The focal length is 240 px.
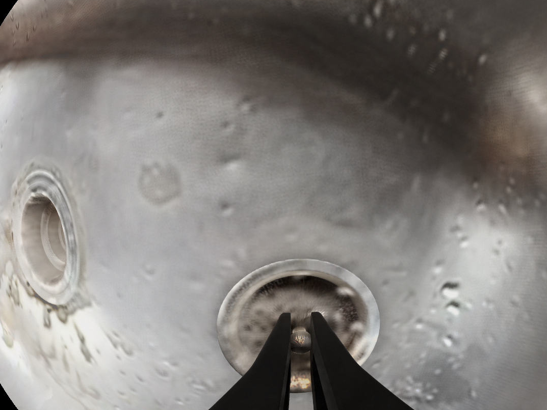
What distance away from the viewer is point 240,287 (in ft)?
0.257

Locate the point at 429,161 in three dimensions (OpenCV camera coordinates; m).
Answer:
(0.075, -0.021, 0.095)

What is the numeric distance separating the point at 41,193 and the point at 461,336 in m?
0.269

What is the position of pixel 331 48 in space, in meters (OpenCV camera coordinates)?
(0.024, -0.070, 0.087)

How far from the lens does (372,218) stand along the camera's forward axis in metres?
0.098

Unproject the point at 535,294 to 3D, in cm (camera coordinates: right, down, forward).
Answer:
(12.5, 4.4, 5.6)

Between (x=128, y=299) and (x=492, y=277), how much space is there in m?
0.194

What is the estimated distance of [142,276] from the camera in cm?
10.3

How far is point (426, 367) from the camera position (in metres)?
0.092

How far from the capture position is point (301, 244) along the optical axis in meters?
0.099

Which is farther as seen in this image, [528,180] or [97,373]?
[97,373]

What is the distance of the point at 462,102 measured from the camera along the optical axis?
0.084 meters

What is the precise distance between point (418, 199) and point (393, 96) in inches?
1.98

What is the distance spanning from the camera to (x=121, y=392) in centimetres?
10.1

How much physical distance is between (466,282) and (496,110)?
0.094 m

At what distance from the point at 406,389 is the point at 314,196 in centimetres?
13.0

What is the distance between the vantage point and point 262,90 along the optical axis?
93 mm

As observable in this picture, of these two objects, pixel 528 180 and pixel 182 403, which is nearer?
pixel 528 180

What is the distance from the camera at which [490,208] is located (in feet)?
0.291

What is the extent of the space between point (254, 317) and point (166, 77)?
0.112 meters
